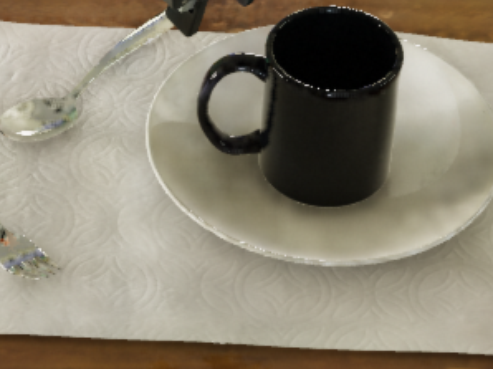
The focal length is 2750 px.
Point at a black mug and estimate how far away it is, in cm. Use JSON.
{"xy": [323, 71], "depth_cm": 170.2}
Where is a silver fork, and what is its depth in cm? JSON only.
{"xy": [23, 250], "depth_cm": 164.9}
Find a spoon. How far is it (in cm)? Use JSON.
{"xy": [48, 121], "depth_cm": 173.9}
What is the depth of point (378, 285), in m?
1.631
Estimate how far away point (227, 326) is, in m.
1.601
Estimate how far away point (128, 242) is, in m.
1.658
